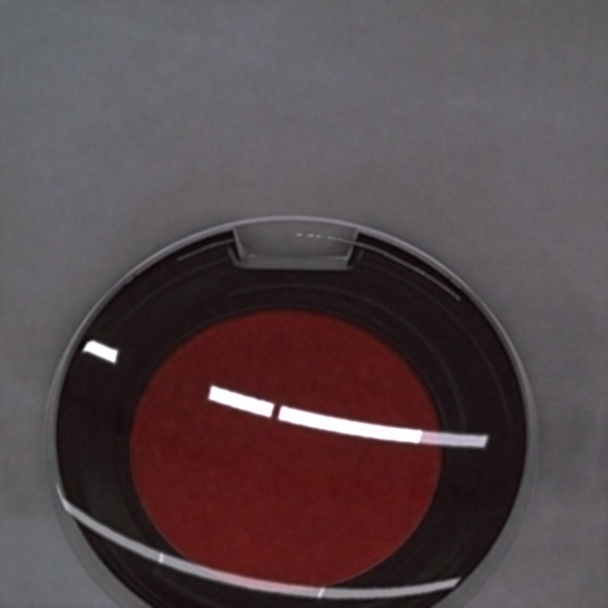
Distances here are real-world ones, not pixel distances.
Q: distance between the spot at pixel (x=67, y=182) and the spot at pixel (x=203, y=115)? 1.9 cm
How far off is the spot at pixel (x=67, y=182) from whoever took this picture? 8.4 cm
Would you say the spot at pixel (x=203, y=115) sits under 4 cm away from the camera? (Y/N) N
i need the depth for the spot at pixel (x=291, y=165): 8.4 cm
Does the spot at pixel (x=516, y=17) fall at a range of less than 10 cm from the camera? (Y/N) Y
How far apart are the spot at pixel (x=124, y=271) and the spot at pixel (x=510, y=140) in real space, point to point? 5.1 cm
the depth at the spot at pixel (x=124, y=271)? 8.7 cm
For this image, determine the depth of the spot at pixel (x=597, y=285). 8.8 cm
